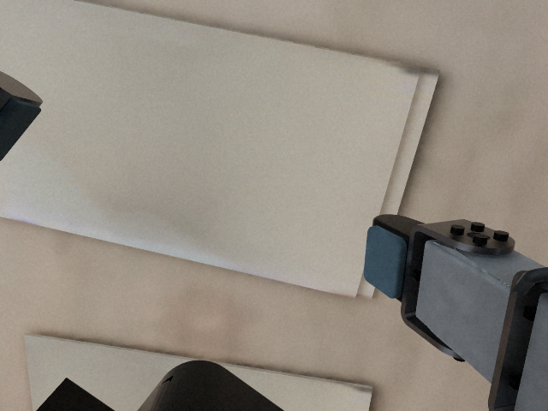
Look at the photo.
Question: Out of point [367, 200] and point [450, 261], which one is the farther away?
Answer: Point [367, 200].

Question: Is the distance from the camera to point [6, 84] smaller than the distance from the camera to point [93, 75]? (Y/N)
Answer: Y.

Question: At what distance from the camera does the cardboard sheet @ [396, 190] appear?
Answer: 30.4 cm.

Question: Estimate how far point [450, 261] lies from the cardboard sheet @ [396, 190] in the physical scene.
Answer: 19.2 cm.

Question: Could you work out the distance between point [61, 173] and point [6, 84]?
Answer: 22.4 cm.

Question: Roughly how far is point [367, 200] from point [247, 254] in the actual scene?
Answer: 10.3 cm.

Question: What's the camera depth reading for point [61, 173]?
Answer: 33.1 cm.

